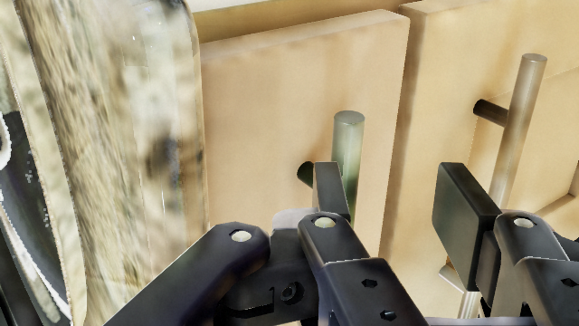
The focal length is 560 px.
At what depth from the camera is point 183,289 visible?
3.93 inches

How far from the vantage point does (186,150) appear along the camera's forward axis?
0.166m

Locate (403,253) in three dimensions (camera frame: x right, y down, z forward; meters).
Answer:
(0.066, 0.052, 0.325)

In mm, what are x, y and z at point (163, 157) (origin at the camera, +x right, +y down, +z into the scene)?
(-37, -2, 162)

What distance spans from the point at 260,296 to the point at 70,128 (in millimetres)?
130

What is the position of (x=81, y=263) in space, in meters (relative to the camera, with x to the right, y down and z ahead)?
(-0.099, 0.048, 0.265)

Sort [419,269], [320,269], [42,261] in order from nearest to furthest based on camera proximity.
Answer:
[320,269], [42,261], [419,269]

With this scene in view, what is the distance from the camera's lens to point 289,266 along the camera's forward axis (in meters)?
0.119

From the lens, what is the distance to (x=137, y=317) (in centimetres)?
9.2

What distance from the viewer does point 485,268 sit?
133 mm

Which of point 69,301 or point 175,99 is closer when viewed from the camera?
point 175,99

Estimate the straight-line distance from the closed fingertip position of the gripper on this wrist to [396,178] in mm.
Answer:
128

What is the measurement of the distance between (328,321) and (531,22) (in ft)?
0.851

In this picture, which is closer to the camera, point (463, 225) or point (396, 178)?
point (463, 225)

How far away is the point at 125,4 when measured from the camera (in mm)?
145

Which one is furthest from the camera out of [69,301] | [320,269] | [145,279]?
[69,301]

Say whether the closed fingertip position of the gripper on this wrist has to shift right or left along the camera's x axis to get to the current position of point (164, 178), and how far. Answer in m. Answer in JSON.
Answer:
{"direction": "left", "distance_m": 0.066}

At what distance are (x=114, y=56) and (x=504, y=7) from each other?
20.9 centimetres

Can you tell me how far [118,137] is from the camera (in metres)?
0.166

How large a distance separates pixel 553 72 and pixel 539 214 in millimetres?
139

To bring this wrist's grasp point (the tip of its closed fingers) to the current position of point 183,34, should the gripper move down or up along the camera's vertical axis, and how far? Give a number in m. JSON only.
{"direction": "up", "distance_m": 0.043}

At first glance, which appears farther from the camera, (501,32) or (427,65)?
(501,32)

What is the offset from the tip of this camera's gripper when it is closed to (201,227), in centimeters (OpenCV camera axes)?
(-5.8, 1.3, 1.2)

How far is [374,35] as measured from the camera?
0.233 m

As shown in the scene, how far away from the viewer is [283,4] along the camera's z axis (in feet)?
0.731

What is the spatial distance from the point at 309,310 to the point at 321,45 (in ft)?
0.401

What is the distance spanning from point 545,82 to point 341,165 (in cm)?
21.1
